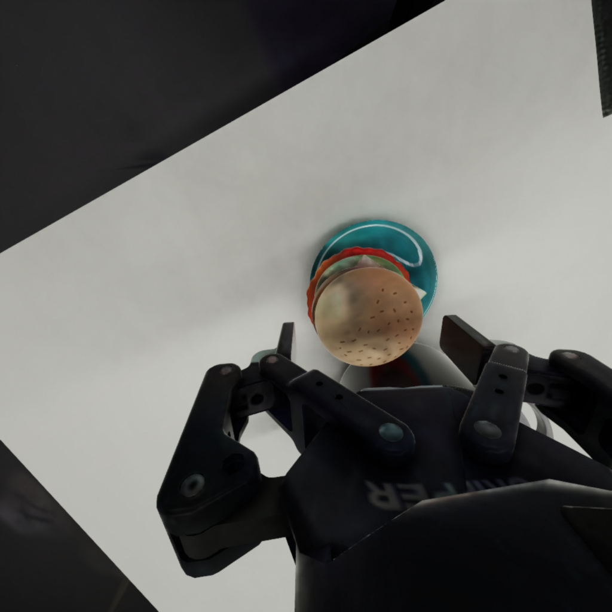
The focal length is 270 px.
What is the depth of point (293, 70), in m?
0.835
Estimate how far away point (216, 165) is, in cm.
20.1
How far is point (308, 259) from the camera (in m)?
0.218
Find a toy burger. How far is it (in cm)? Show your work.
Pixel: (381, 330)
Endpoints: (315, 316), (422, 316)
Size in pixels = 422 − 315 = 107 px
True size ≈ 6.5 cm
Depth = focal length × true size / size in pixels = 270 × 6.5 / 107 = 16.4 cm
